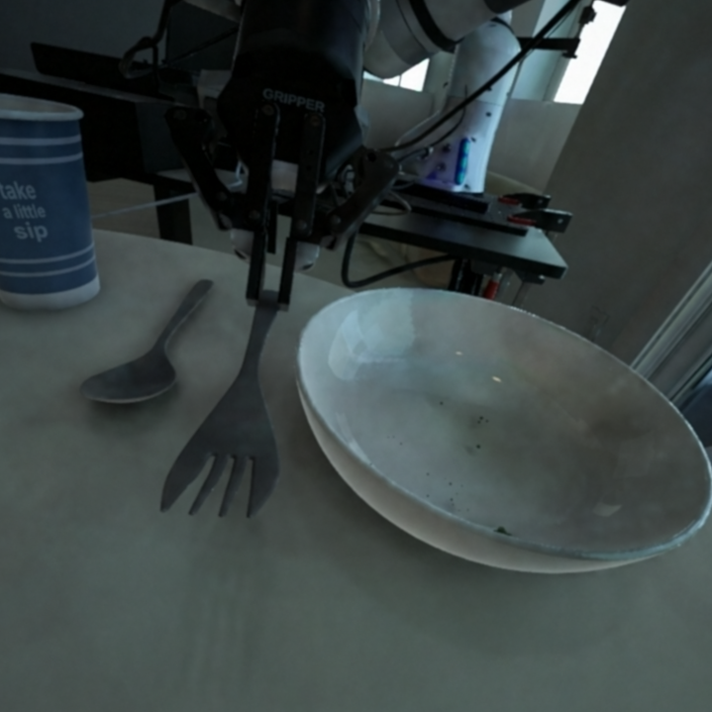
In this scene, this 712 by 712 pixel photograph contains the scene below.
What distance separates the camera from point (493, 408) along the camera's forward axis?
227mm

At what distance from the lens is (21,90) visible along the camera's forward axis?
1.979ft

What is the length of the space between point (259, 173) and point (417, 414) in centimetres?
15.7

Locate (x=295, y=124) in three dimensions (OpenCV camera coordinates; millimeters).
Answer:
(-35, -128, 217)

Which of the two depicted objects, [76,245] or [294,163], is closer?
[294,163]

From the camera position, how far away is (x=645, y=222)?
1.099 metres

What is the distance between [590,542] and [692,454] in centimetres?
5.8

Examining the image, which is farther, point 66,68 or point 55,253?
point 66,68

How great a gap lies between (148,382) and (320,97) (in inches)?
7.47

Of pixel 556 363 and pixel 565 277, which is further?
pixel 565 277

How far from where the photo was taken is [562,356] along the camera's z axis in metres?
0.229

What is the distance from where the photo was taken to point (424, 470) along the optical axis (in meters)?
0.177

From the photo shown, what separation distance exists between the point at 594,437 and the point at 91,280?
0.339m

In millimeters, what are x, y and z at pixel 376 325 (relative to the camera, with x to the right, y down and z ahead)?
(12, -17, 237)

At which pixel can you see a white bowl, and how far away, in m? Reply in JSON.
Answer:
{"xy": [422, 432], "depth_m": 0.201}

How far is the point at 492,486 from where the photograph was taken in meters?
0.177

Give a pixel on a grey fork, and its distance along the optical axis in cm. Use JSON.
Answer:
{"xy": [252, 440], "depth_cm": 11.3}

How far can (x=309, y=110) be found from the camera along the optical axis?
22.0cm

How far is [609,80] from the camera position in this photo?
122.7 cm
